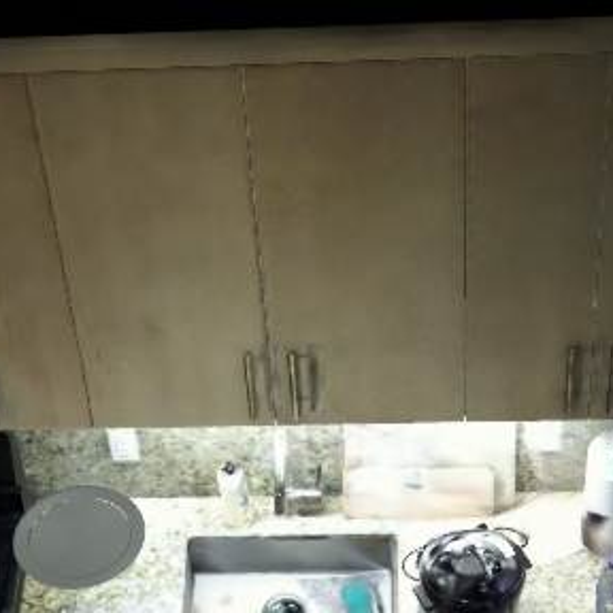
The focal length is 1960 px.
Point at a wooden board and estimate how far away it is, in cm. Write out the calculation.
Pixel: (460, 499)
Endpoints: (343, 492), (493, 490)
Apparent span = √((493 - 343)² + (492 - 490)²) = 150 px
True span ≈ 36.8 cm
Depth = focal length · true span / apparent span = 1960 · 36.8 / 150 = 480.9 cm
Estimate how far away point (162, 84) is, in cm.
368.5
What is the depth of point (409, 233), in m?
3.917
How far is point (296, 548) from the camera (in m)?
4.887
